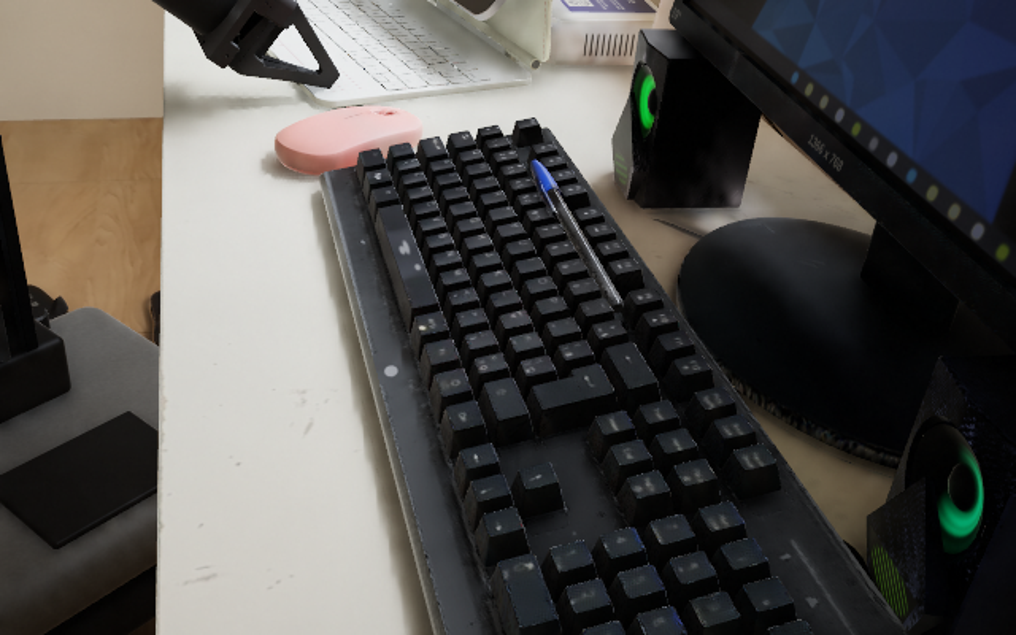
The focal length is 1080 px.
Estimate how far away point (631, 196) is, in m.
0.71
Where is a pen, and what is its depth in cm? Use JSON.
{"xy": [546, 181], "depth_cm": 60.5}
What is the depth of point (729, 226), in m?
0.67
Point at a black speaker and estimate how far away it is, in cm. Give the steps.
Pixel: (681, 110)
Edge pixels: (667, 209), (703, 55)
Span in pixels = sqrt((703 - 667)^2 + (209 - 55)^2) = 158 px
True span: about 10.2 cm
Distance from the camera = focal length * true span / span in pixels = 1080 * 10.2 / 158 = 69.7 cm
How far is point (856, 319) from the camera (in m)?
0.57
